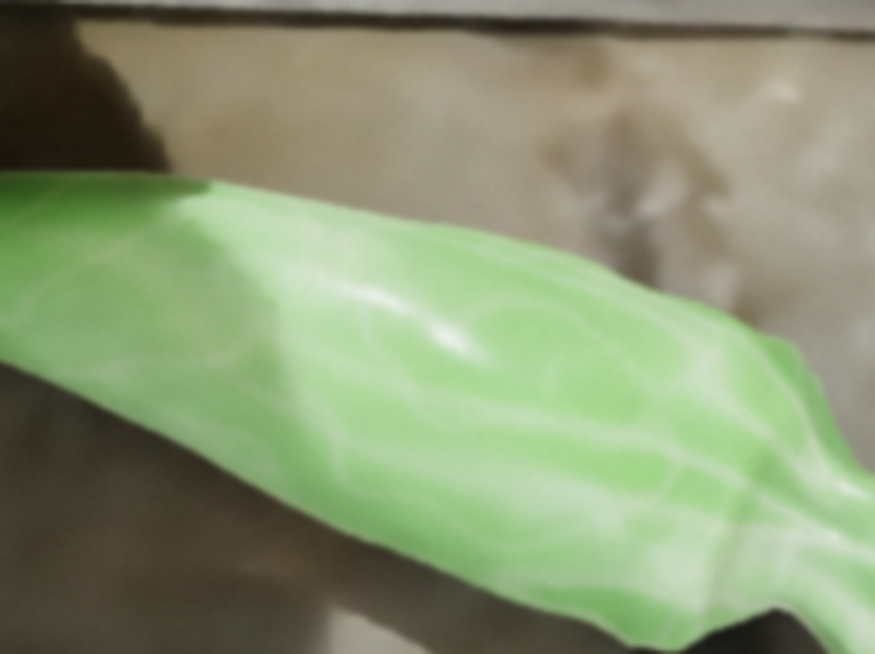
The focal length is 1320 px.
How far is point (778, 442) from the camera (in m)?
0.21
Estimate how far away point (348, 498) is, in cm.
21.5
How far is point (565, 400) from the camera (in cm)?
20.5
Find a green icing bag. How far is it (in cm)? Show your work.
Location: (201, 316)
Endpoints: (437, 565), (559, 251)
Apparent size = √((559 − 437)² + (565 − 251)²) = 337 px
Physical size ≈ 5.6 cm
Distance from the camera = focal length × physical size ÷ apparent size = 1320 × 5.6 ÷ 337 = 21.9 cm
